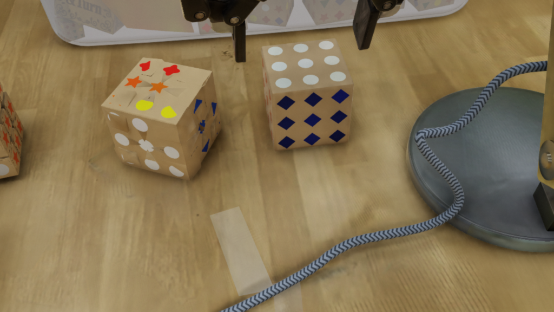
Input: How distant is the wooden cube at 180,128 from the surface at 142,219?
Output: 66 mm
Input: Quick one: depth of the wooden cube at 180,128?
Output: 338 mm
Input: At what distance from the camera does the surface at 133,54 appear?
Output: 479 mm
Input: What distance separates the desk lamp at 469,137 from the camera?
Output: 374 mm
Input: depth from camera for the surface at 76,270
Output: 325 mm
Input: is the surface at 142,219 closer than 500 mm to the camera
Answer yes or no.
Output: yes
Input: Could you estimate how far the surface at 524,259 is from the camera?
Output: 320 mm
